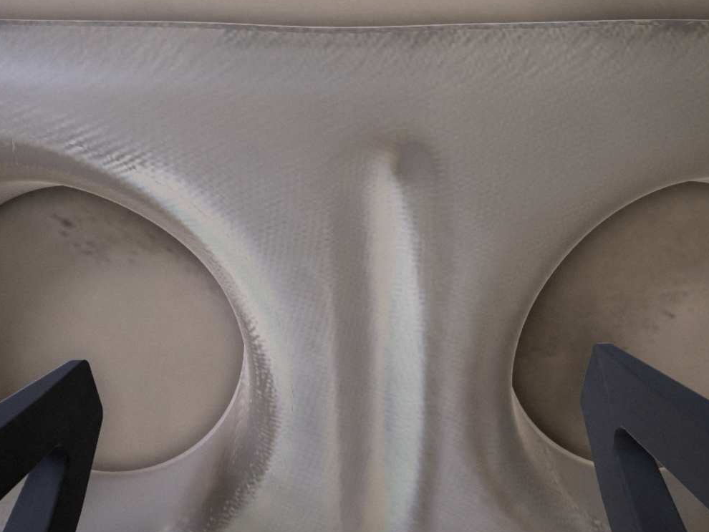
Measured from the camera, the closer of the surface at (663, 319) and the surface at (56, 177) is the surface at (56, 177).
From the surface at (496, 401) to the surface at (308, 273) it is 4.2 centimetres.
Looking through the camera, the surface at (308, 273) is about 10.9 centimetres away.
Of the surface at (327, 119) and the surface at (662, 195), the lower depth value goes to the surface at (327, 119).
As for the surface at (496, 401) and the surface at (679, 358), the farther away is the surface at (679, 358).
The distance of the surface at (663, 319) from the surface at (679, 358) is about 1.1 centimetres.
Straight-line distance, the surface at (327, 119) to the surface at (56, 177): 4.8 centimetres.
